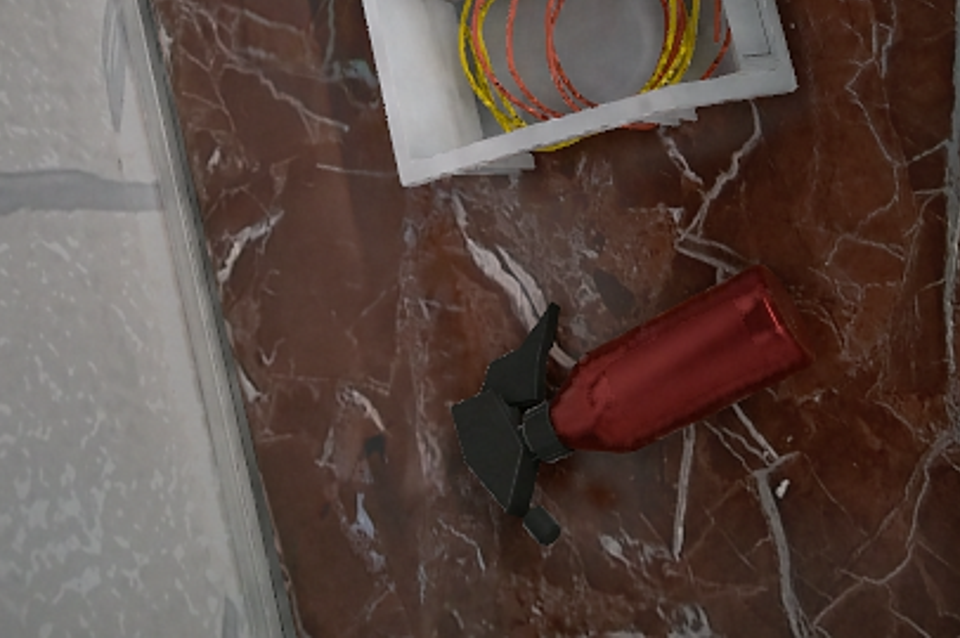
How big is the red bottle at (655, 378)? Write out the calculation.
Actual size ≈ 12.5 cm
Opposite edges: (553, 430), (796, 309)
Size in pixels = √((796 - 553)² + (430 - 309)²) = 271 px
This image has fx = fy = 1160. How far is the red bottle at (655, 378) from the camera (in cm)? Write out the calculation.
Distance from the camera = focal length · actual size / size in pixels = 1160 · 12.5 / 271 = 53.5 cm
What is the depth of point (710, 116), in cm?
56.4
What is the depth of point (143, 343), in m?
0.676
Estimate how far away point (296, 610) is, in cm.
64.3
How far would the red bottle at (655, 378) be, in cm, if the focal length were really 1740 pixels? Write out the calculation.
Distance from the camera = focal length · actual size / size in pixels = 1740 · 12.5 / 271 = 80.3 cm
